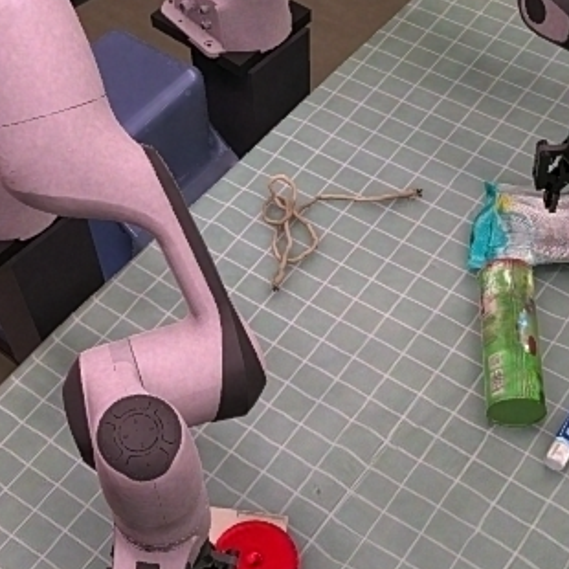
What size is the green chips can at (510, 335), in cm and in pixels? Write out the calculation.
Real size: about 20.6 cm
Edges: (504, 262), (518, 427)
Size in the image = sqrt((518 - 504)^2 + (427 - 262)^2) = 166 px
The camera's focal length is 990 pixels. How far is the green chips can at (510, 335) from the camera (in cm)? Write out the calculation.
Depth = focal length * real size / size in the image = 990 * 20.6 / 166 = 122.9 cm
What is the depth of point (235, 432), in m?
1.207
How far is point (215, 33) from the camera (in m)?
1.566
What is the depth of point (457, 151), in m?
1.429
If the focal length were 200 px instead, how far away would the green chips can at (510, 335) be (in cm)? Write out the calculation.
Depth = focal length * real size / size in the image = 200 * 20.6 / 166 = 24.8 cm
